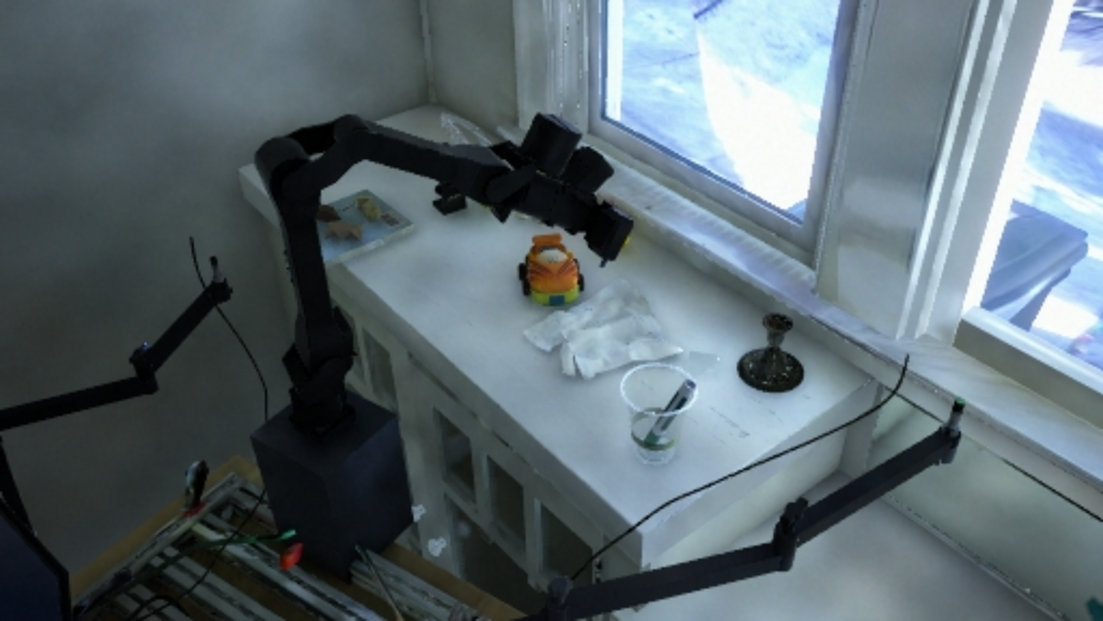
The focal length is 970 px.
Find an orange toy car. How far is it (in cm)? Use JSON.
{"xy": [552, 266], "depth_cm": 149.8}
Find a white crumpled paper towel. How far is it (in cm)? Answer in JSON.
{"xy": [621, 294], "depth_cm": 152.1}
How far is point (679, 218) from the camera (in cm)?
157.3
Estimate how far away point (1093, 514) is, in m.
1.188
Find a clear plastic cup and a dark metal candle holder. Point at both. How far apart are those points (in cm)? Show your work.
Clear plastic cup: pixel (651, 425), depth ≈ 118.7 cm
Dark metal candle holder: pixel (774, 359), depth ≈ 135.2 cm
Difference in the image plane ≈ 20.2 cm
Depth difference = 135.2 - 118.7 = 16.5 cm
Straight-line distance = √(difference in the image plane² + depth difference²) = √(20.2² + 16.5²) = 26.1 cm
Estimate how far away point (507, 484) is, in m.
1.501
